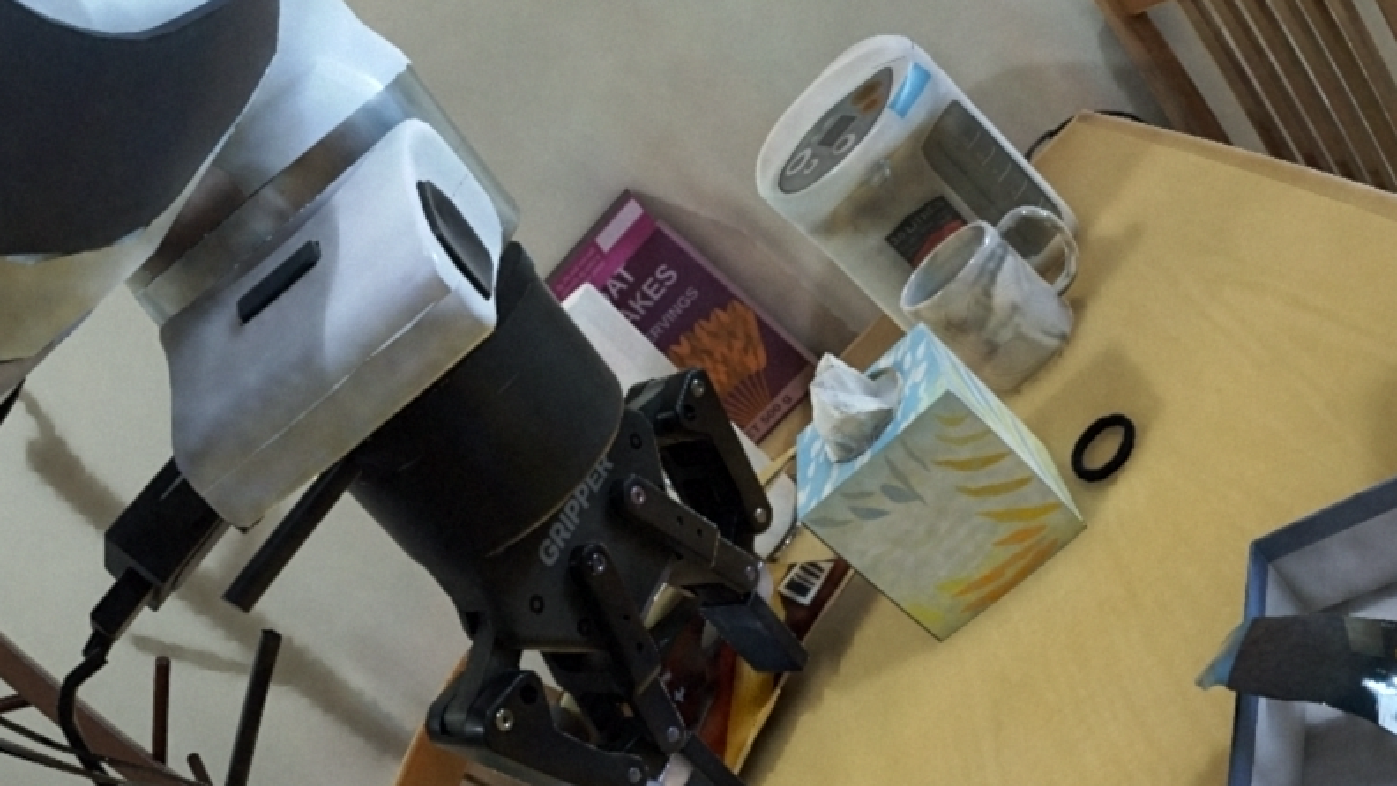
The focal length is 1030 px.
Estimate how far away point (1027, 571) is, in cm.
59.3
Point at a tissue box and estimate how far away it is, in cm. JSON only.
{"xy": [935, 459], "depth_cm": 57.0}
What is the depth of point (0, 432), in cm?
127.2
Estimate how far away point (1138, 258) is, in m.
0.740
